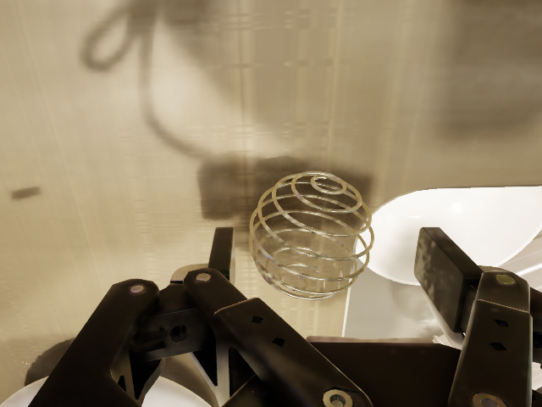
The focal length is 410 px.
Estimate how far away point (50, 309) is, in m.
0.24
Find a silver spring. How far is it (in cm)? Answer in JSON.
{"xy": [315, 173], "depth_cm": 16.9}
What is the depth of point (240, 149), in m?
0.18
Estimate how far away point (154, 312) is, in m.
0.11
